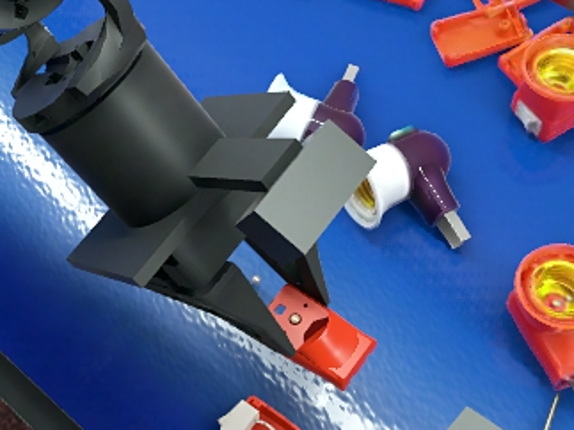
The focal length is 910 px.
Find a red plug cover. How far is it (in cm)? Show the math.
Location: (350, 347)
Opposite edges: (296, 364), (332, 311)
Span in the image = √((332 - 296)² + (364 - 311)²) = 64 px
Physical span ≈ 3.0 cm
Distance = focal length · physical span / span in the image = 910 · 3.0 / 64 = 42.7 cm
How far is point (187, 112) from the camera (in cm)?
35.7
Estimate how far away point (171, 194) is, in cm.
35.9
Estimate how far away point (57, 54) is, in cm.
38.1
